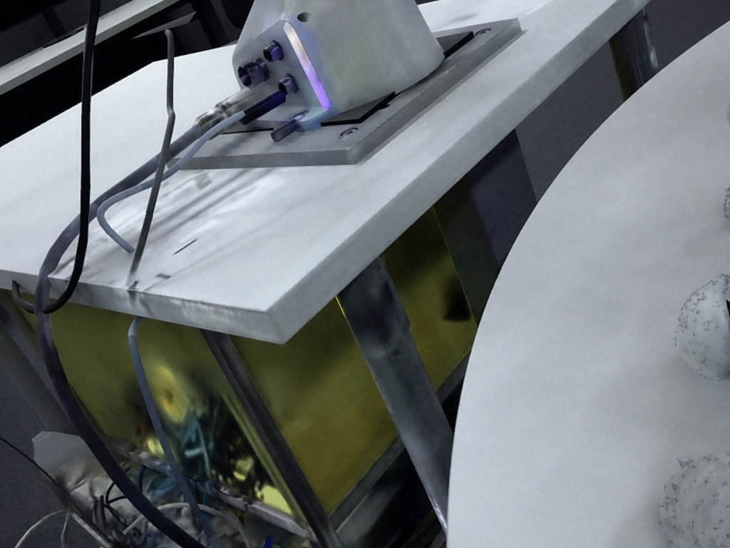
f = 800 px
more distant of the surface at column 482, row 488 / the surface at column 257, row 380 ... the surface at column 257, row 380
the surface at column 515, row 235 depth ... 0.711 metres
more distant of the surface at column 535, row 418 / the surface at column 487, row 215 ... the surface at column 487, row 215
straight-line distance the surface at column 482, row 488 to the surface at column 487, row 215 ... 0.384 metres
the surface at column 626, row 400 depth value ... 0.334 metres
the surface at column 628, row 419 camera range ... 0.325 metres
